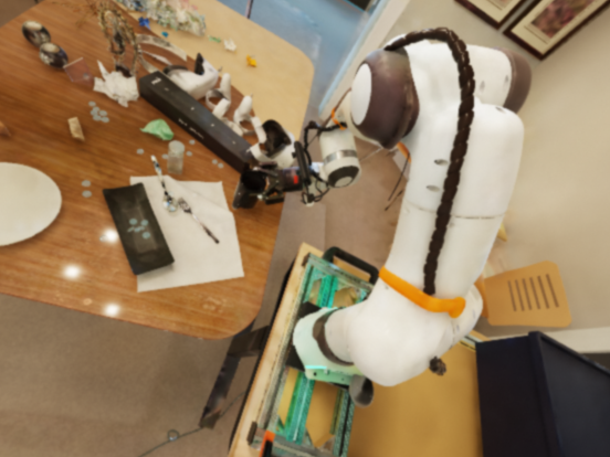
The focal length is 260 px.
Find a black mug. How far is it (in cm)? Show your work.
Location: (244, 188)
Endpoints: (244, 208), (256, 171)
Size in the image = √((256 − 244)² + (208 − 171)²) = 39 px
Physical size ≈ 12.0 cm
Depth = focal length × physical size ÷ size in the image = 260 × 12.0 ÷ 39 = 80.0 cm
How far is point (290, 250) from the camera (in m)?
1.823
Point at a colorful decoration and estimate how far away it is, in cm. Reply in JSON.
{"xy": [154, 1], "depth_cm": 98.4}
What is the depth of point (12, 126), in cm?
69.4
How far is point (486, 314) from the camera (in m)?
1.693
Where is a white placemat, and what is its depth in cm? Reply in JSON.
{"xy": [212, 263], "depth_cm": 76.0}
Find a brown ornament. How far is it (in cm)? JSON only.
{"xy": [118, 35], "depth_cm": 77.7}
